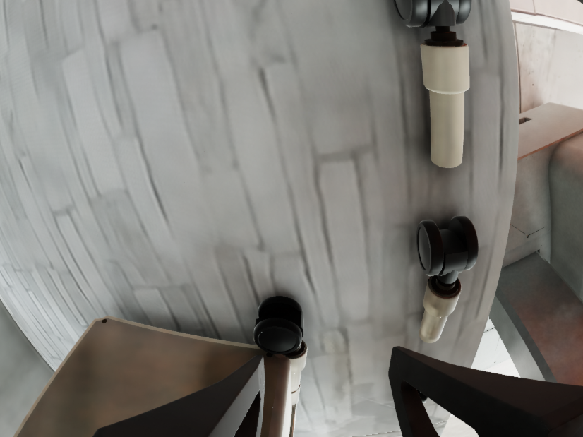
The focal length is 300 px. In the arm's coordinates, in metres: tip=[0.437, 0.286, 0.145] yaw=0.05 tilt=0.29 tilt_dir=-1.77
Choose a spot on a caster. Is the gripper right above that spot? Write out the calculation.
Caster: at (461, 250)
Going straight down, the gripper lands at: (327, 260)
Offset right in the picture ≈ 0.064 m
Offset up in the picture ≈ 0.027 m
Picture right, in the arm's axes = (cos(yaw), sin(yaw)) = (cos(0.05), sin(0.05)) = (0.999, 0.050)
Picture up, in the arm's axes = (-sin(yaw), cos(yaw)) = (-0.050, 0.999)
Move = offset right * picture right + offset up * picture up = 0.064 * (0.999, 0.050) + 0.027 * (-0.050, 0.999) = (0.063, 0.030) m
New position = tip + move = (0.437, 0.286) + (0.063, 0.030) = (0.500, 0.316) m
Length of the move = sqrt(0.063^2 + 0.030^2) = 0.070 m
Lined up (within 0.02 m)? 0.070 >= 0.02, so no
